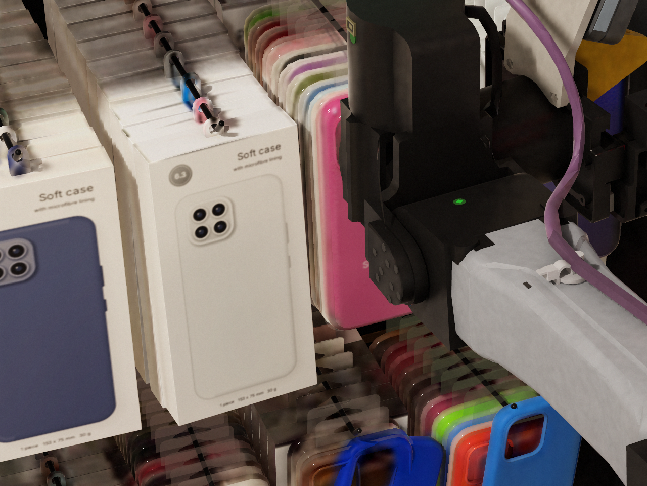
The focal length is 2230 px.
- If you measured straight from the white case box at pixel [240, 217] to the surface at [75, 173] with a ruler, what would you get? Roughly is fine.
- 0.1 m
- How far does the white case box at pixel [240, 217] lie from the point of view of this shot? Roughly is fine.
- 1.3 m
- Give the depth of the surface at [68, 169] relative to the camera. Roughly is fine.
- 1.2 m
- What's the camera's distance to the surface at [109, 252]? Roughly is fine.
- 1.3 m
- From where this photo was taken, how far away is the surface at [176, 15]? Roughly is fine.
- 1.4 m
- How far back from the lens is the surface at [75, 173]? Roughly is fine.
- 1.2 m
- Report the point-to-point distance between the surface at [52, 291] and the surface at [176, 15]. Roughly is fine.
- 0.2 m
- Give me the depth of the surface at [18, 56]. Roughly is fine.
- 1.3 m
